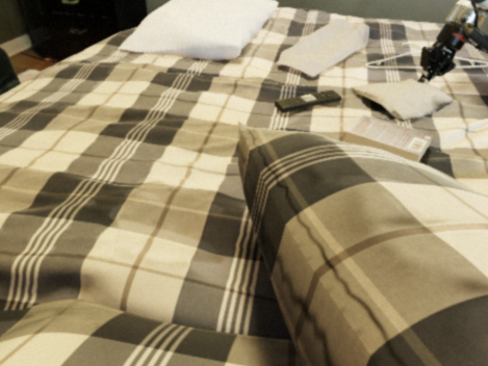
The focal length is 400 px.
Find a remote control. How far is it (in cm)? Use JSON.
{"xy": [293, 104], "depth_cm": 107.0}
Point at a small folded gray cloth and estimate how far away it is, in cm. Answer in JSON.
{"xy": [416, 105], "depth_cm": 108.2}
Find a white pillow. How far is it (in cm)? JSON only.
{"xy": [226, 17], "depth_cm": 146.8}
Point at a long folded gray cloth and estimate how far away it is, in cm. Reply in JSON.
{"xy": [322, 53], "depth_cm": 141.2}
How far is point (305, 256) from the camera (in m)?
0.325
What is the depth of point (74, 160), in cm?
81.7
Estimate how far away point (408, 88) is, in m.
1.148
